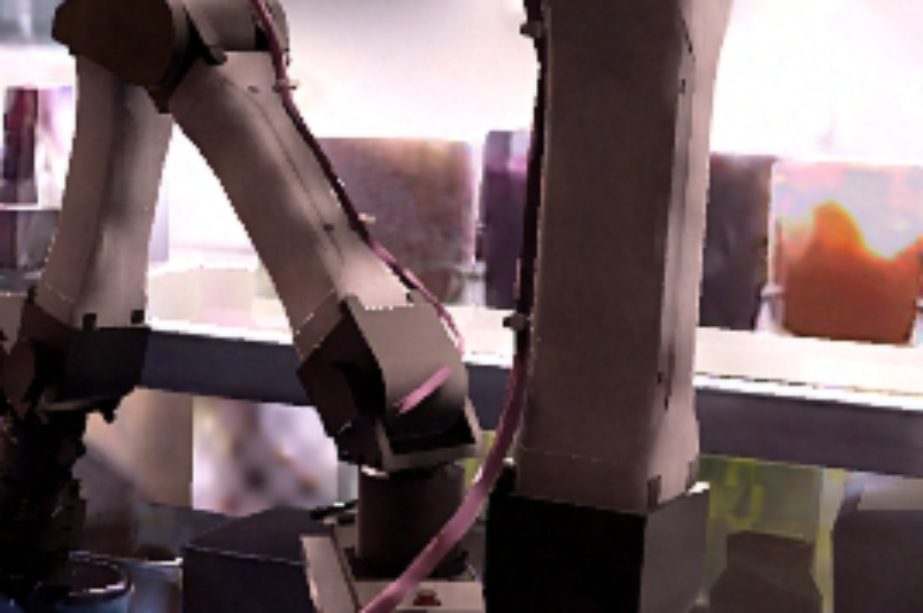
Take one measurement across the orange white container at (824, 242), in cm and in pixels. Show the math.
True span ≈ 13.6 cm
Opposite edges: (851, 340), (865, 159)
Span in pixels = sqrt((865 - 851)^2 + (340 - 159)^2) = 182 px
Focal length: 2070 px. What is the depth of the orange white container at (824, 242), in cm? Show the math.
Depth = focal length * true span / span in pixels = 2070 * 13.6 / 182 = 154.7 cm
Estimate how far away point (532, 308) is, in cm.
76.4
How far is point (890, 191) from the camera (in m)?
1.538
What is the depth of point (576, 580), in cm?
73.5
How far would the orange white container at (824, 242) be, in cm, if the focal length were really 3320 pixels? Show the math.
Depth = focal length * true span / span in pixels = 3320 * 13.6 / 182 = 248.1 cm
